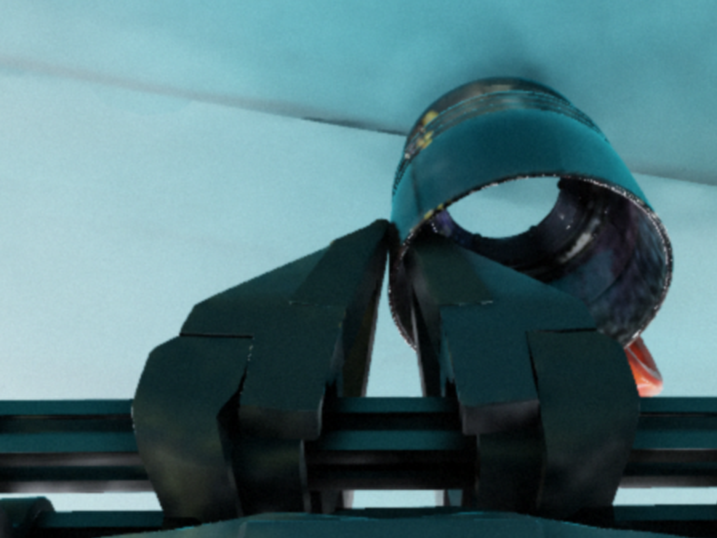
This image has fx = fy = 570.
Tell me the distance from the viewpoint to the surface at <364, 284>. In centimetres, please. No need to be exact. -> 12 centimetres
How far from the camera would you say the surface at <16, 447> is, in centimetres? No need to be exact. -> 9 centimetres
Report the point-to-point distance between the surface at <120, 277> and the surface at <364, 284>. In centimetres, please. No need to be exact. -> 18 centimetres
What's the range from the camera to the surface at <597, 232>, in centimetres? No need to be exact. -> 18 centimetres
